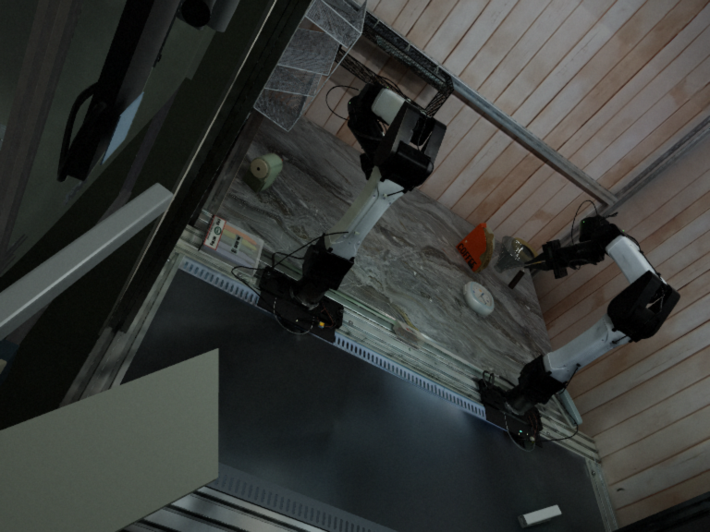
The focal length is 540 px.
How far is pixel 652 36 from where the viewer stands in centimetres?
154.0

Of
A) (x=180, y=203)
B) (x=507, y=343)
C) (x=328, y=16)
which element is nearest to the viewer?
(x=180, y=203)

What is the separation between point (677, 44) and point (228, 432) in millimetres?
1596

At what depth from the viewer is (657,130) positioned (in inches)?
67.02

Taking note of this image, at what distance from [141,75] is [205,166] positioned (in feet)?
0.930

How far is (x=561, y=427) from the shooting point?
143.5 centimetres

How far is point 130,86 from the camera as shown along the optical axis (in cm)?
38.9

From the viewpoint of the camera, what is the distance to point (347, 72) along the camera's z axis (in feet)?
5.420

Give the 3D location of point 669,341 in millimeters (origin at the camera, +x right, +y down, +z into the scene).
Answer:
(844, 202, 1445)

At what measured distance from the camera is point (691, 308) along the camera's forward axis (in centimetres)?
143.7

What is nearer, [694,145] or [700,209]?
[700,209]

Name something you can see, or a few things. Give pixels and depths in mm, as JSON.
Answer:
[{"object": "ribbed dripper", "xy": [520, 255], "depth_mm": 1554}, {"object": "white alarm clock", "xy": [472, 291], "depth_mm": 1559}, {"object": "white wire basket", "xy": [358, 18], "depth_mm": 1356}, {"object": "orange coffee filter holder", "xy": [472, 259], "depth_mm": 1710}]

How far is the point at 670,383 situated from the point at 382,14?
4.157ft

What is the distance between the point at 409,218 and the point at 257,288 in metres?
0.716

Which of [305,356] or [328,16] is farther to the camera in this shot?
[328,16]

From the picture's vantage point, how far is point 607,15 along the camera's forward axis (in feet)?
4.984

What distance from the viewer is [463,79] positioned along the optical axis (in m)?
1.653

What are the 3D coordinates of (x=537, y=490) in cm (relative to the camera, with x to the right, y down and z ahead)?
(40.9, 50.4, 120.7)
